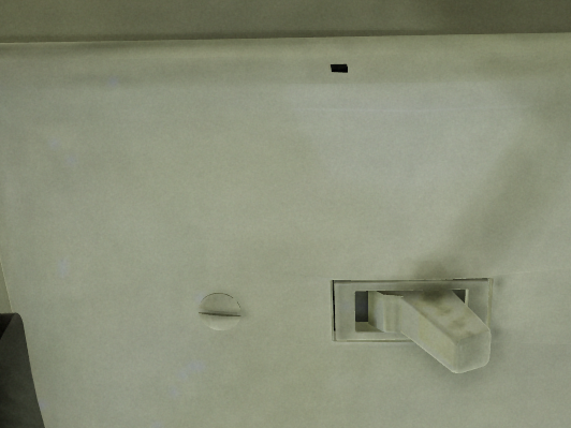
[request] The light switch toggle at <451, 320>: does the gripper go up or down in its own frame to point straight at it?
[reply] It's down in the gripper's frame.
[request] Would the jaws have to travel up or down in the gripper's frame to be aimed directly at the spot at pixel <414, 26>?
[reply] It's up in the gripper's frame.
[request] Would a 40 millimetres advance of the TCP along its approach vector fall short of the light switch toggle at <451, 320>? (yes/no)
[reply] no
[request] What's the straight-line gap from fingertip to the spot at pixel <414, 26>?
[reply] About 4.4 centimetres straight-line.
